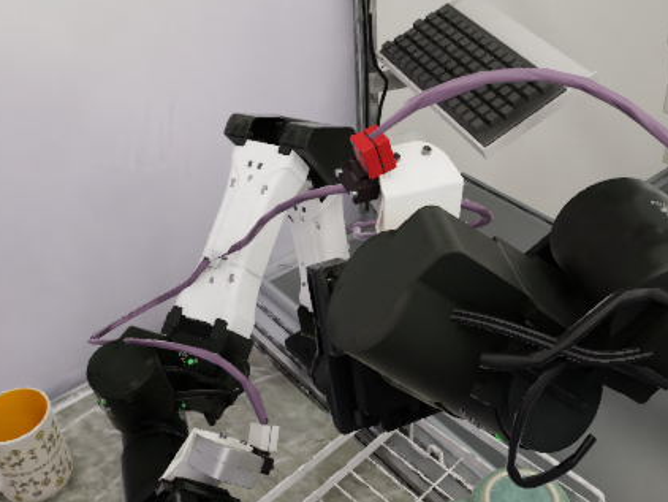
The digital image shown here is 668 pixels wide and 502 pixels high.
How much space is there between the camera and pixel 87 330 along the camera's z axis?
1.19m

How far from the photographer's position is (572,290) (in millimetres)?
381

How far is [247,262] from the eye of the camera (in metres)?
0.74

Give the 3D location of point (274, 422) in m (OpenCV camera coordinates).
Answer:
(-0.079, 0.226, 1.077)

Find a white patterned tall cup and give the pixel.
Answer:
(35, 463)

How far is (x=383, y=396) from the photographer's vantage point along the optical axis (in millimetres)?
447

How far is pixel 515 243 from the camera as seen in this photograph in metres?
1.36

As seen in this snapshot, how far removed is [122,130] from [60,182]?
0.345ft

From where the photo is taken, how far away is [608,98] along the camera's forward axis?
0.41 m

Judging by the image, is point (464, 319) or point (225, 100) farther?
point (225, 100)

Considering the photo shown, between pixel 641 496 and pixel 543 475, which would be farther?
pixel 641 496

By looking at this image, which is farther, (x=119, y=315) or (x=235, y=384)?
(x=119, y=315)

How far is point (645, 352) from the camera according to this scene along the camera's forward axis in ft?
1.04

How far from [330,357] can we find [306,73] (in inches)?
33.21

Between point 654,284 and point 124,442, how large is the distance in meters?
0.49

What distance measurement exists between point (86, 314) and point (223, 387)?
52.8 cm

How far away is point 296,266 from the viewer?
134.0 cm

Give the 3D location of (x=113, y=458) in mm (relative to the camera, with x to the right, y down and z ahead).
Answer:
(-284, 266, 1044)
